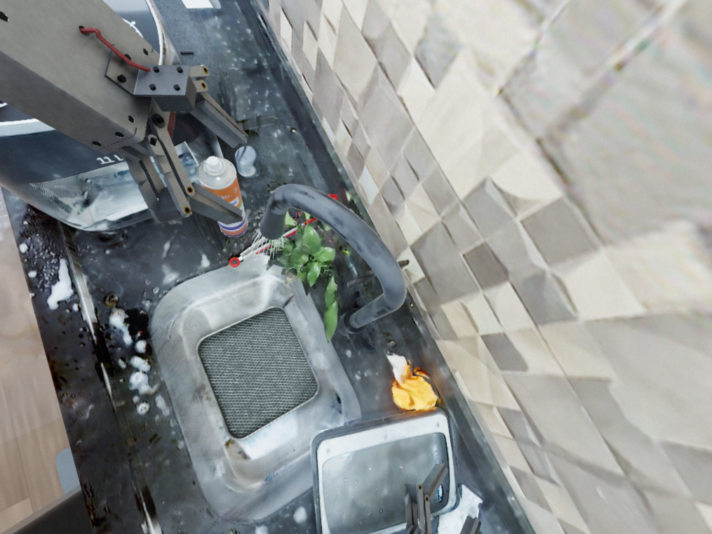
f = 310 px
nearer of the green leafy plant at (311, 264) and the mesh tray at (236, 373) - the green leafy plant
depth at the crumpled yellow-orange cloth at (407, 388) - 63cm
farther from camera (the spot at (135, 194) vs the clear short cylinder at (254, 168)) - the clear short cylinder at (254, 168)
